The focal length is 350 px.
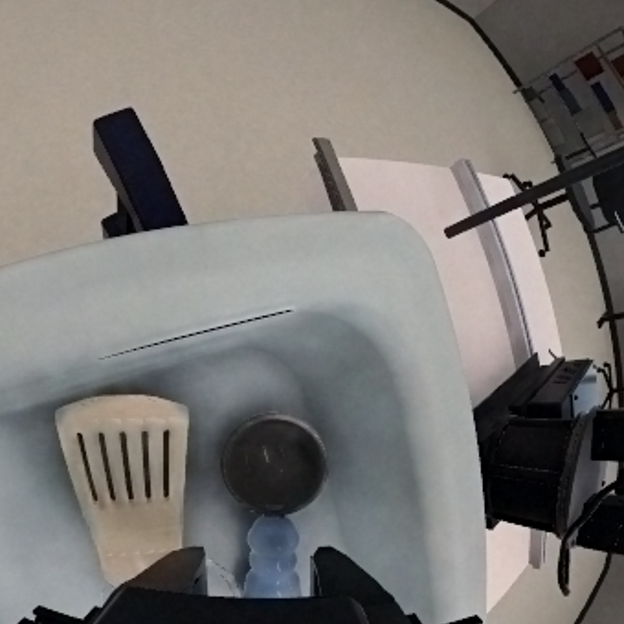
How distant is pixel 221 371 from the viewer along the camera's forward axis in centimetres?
12.6

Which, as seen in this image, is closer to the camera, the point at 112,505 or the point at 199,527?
the point at 112,505

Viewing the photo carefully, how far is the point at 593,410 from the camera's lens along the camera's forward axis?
6.96 inches

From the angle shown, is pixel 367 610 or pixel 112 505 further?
pixel 112 505

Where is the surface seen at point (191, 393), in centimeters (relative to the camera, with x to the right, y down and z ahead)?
(-4.4, 3.0, 11.8)

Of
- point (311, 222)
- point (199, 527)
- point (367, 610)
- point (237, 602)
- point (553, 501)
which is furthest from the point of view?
point (553, 501)

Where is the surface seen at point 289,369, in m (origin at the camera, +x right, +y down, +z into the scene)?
(-0.009, 0.022, 0.132)

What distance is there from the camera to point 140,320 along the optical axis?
60 mm

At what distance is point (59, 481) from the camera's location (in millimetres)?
86

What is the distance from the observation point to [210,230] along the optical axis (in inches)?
2.77

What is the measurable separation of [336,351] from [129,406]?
2.58 inches

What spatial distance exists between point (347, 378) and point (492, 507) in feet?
0.68

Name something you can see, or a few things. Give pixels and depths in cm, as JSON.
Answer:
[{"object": "blue handled scoop", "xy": [281, 454], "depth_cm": 12.6}, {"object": "spatula", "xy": [123, 549], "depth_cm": 8.9}]

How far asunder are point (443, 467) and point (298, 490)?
55 mm

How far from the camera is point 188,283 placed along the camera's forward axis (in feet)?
0.22

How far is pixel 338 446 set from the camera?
12.1 centimetres

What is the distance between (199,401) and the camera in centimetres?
11.9

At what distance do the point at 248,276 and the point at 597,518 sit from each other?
10.37 inches
